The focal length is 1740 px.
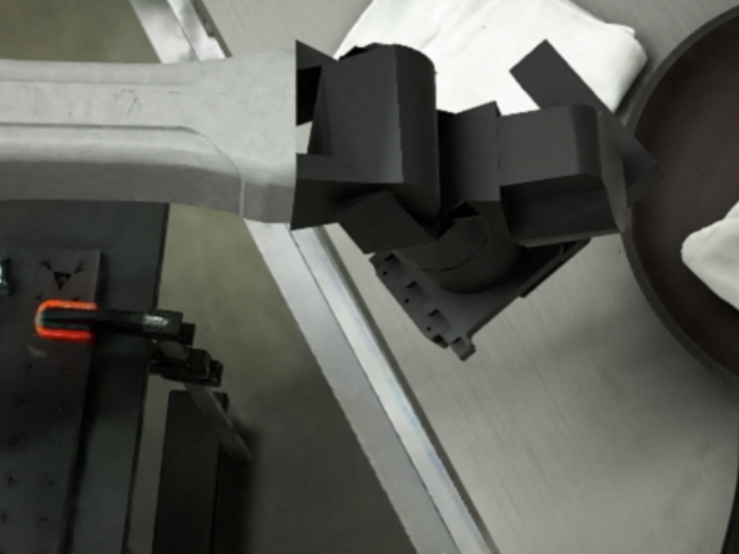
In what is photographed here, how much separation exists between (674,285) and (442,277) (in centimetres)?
33.8

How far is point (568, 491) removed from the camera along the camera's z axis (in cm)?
111.4

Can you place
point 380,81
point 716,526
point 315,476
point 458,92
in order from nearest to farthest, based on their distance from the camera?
point 380,81 → point 716,526 → point 458,92 → point 315,476

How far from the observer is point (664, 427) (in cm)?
112.6

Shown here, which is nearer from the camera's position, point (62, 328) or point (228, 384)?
point (62, 328)

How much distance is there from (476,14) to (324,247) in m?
0.44

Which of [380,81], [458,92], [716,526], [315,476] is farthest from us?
[315,476]

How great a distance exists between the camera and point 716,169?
1.19 m

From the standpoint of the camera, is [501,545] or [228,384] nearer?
[501,545]

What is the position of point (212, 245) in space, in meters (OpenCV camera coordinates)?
(-0.198, -0.039, 2.190)

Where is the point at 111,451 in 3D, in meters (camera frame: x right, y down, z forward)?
(-0.172, 0.116, 1.160)

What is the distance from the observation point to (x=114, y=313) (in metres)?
1.15

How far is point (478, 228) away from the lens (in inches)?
32.57

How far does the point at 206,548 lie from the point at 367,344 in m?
0.49

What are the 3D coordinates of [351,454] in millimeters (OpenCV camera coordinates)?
(-22, 213, 2084)

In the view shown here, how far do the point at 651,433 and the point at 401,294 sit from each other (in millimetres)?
281

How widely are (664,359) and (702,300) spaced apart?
0.05 metres

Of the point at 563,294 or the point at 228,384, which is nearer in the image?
the point at 563,294

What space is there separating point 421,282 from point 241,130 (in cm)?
20.6

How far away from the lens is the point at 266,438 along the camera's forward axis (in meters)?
2.10

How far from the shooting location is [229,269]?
217.7 cm

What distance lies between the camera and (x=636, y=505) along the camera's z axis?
3.636 feet

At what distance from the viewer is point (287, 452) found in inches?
82.21
